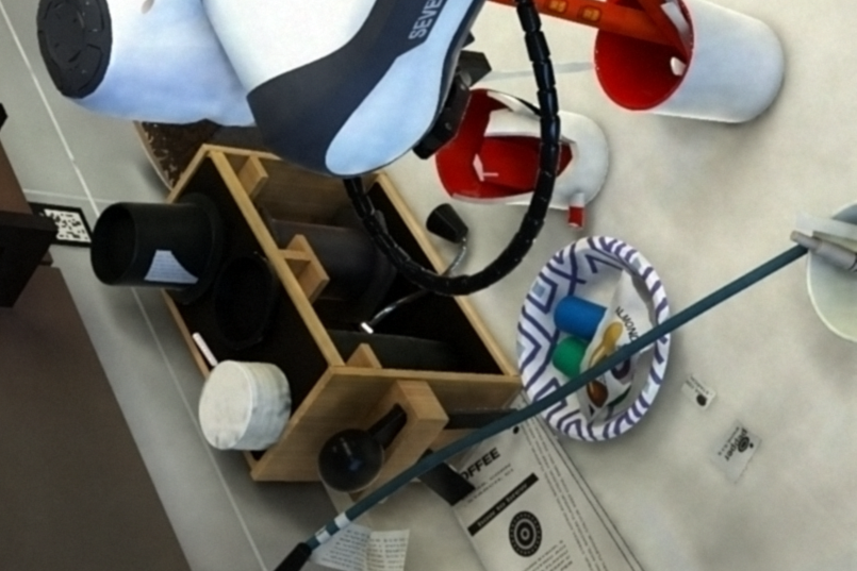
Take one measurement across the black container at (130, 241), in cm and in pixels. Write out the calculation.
Physical span ~ 11.1 cm
Edges: (90, 247), (226, 247)
Span in pixels = 226 - 90 = 136 px
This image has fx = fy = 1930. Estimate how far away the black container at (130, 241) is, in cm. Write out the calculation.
Distance = focal length * physical span / span in pixels = 1930 * 11.1 / 136 = 157.5 cm
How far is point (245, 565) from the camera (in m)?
1.43
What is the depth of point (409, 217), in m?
1.65
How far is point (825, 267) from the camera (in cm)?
121.7
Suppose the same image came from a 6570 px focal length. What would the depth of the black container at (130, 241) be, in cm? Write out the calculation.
Distance = focal length * physical span / span in pixels = 6570 * 11.1 / 136 = 536.2 cm
